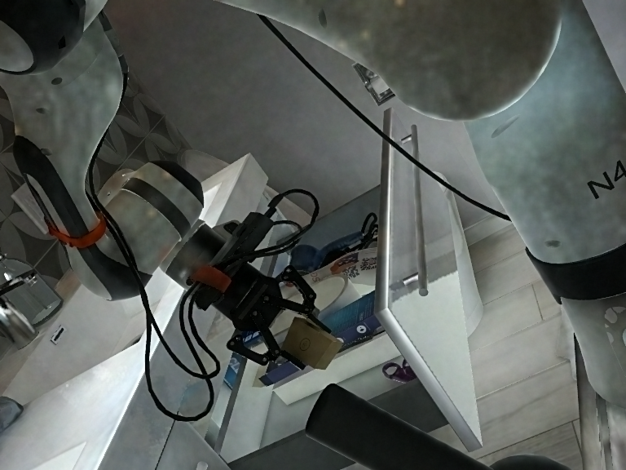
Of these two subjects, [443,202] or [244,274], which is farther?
[443,202]

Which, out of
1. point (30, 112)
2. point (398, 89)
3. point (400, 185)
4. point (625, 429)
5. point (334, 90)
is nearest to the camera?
point (398, 89)

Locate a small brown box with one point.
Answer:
(319, 351)

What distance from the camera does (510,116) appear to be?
1.729 ft

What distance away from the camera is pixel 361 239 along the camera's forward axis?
59.42 inches

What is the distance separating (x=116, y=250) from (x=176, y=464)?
270 mm

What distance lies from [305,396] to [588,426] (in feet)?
2.13

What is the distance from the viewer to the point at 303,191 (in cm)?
95.8

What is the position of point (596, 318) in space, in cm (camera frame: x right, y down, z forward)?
(20.7, 6.1, 55.2)

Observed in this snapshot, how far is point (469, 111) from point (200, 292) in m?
0.56

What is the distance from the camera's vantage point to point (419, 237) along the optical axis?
1.04 m

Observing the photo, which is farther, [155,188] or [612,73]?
[155,188]

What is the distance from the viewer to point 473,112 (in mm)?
421

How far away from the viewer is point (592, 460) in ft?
1.89

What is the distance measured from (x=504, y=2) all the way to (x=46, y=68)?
0.35 m

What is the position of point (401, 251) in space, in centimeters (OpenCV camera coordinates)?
(12.1, 2.3, 103.5)

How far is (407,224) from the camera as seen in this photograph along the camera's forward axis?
114.8 centimetres

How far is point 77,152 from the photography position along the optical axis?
74.3cm
